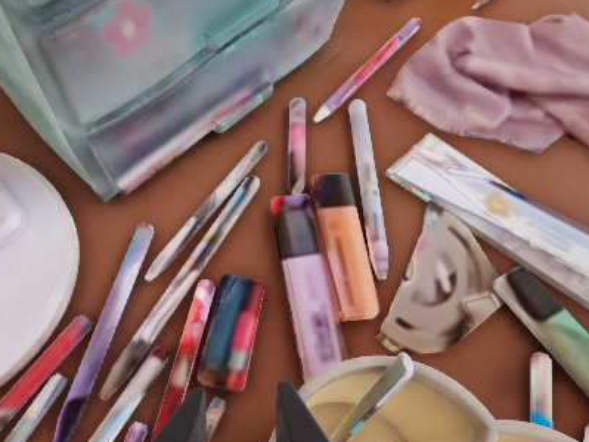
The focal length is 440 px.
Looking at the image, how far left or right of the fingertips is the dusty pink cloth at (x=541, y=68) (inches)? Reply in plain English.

That's 8.3 in right.

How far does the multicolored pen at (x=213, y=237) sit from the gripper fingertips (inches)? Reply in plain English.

The multicolored pen at (x=213, y=237) is 6.3 in away.

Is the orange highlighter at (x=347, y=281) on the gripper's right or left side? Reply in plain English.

I'd say right.

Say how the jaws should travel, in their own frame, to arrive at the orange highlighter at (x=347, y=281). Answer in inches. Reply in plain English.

Using the gripper's own axes, the move from the fingertips to the orange highlighter at (x=347, y=281) is 2.2 in right, 1.6 in down and 5.3 in forward.

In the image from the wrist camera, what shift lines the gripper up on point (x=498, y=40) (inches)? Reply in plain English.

Needs 7.4 in right and 2.9 in up to point at point (x=498, y=40).

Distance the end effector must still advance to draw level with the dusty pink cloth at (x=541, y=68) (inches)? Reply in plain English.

10.9 in more.

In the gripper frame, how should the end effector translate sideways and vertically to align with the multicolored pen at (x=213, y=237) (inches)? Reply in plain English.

The in-plane displacement from the gripper axis to the multicolored pen at (x=213, y=237) amounts to 0.8 in left and 1.0 in down.

